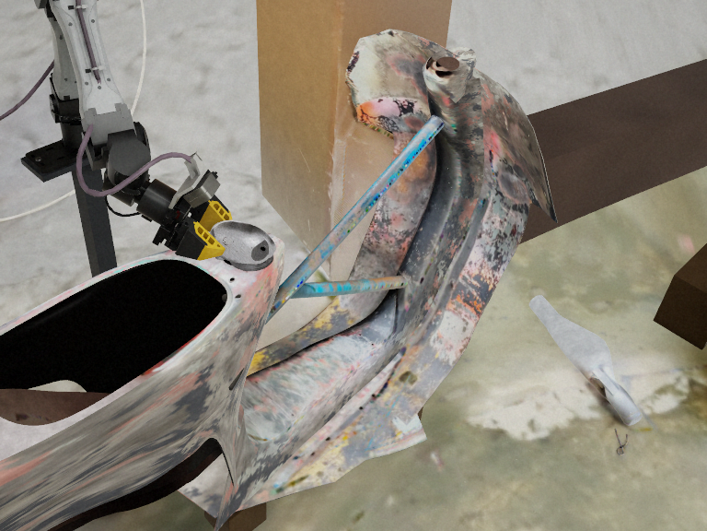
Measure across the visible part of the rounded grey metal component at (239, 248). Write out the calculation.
Physical size ~ 7.1 cm
Opposite edges: (234, 267), (248, 224)
Apparent size = sqrt((248 - 234)**2 + (267 - 224)**2) = 45 px
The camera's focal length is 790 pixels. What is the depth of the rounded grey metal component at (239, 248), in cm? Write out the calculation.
Distance from the camera = focal length * physical size / apparent size = 790 * 7.1 / 45 = 124.6 cm
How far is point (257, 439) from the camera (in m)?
1.432
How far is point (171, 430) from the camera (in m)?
1.134
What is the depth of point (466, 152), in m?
1.555
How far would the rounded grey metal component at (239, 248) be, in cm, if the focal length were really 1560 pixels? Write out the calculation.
Distance from the camera = focal length * physical size / apparent size = 1560 * 7.1 / 45 = 246.1 cm
